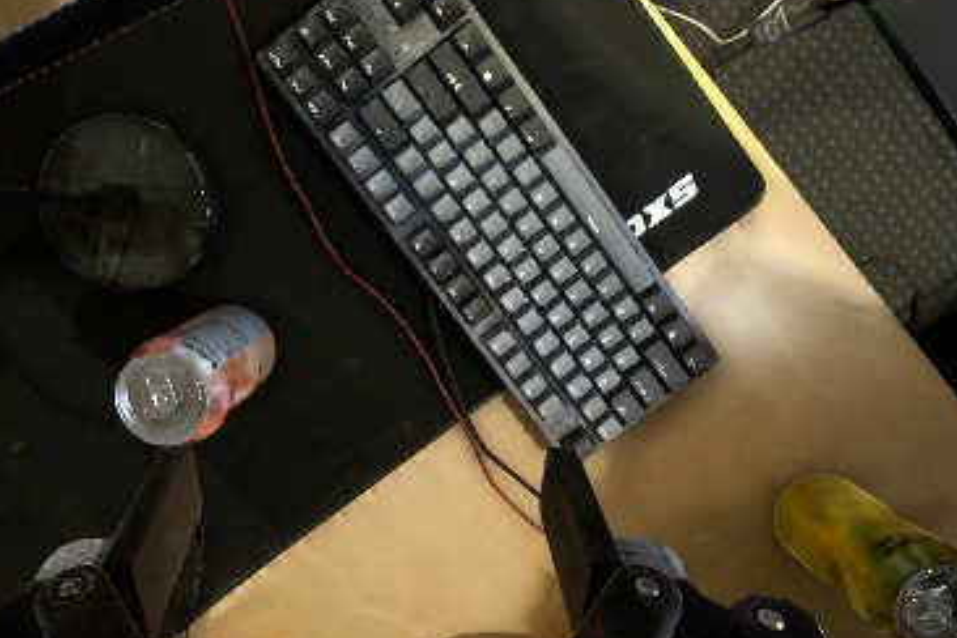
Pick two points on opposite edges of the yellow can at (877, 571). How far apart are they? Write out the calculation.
Actual size: about 6.2 cm
Opposite edges: (855, 608), (907, 523)
Size in the image = sqrt((907 - 855)^2 + (608 - 523)^2) = 100 px
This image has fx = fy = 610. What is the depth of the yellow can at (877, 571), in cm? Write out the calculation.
Depth = focal length * actual size / size in the image = 610 * 6.2 / 100 = 37.8 cm
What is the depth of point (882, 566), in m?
0.361
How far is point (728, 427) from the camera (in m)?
0.457
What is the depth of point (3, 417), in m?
0.471
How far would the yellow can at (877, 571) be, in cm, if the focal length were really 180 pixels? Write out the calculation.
Depth = focal length * actual size / size in the image = 180 * 6.2 / 100 = 11.2 cm
